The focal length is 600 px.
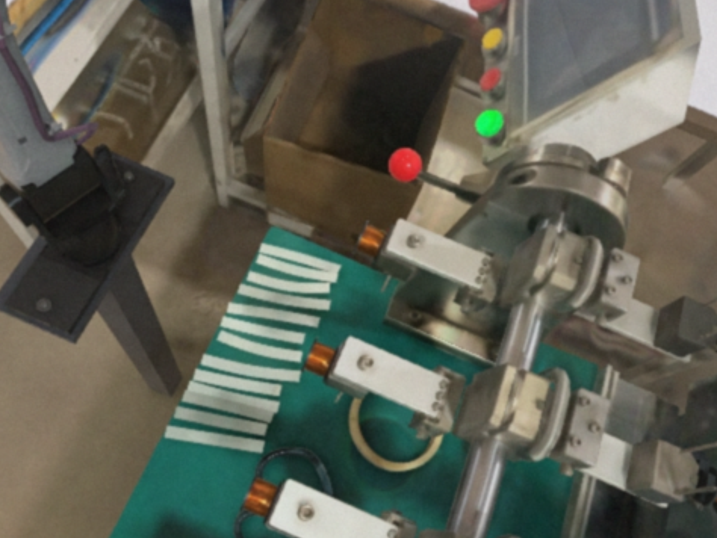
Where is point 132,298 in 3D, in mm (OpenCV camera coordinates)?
(-313, 41, 822)

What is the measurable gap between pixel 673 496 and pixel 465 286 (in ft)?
0.618

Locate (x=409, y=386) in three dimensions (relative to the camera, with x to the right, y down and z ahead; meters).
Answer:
(0.035, 0.081, 0.411)

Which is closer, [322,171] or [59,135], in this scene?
[59,135]

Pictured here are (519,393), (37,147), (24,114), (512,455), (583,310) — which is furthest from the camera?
(37,147)

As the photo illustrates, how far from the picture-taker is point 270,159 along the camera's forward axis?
3.778 feet

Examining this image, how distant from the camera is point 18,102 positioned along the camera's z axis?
0.452 m

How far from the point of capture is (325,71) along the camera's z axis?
5.001ft

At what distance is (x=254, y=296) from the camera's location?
2.250ft

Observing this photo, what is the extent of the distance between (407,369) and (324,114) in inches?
46.75

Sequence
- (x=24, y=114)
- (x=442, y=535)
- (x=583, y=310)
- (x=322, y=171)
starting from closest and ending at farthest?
1. (x=442, y=535)
2. (x=583, y=310)
3. (x=24, y=114)
4. (x=322, y=171)

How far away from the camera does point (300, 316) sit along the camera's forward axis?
2.239 feet

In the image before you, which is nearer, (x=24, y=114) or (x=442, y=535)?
(x=442, y=535)

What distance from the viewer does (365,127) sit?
1.510 metres

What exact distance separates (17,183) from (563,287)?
45.6cm

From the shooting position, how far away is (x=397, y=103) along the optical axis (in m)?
1.526

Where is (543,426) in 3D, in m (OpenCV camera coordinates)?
(0.112, 0.095, 0.362)

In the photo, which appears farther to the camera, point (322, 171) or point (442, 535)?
point (322, 171)

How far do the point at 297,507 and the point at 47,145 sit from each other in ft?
1.200

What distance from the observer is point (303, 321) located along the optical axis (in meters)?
0.680

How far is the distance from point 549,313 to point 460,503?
0.151m

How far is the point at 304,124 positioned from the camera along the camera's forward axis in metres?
1.482

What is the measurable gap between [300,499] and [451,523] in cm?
9.4
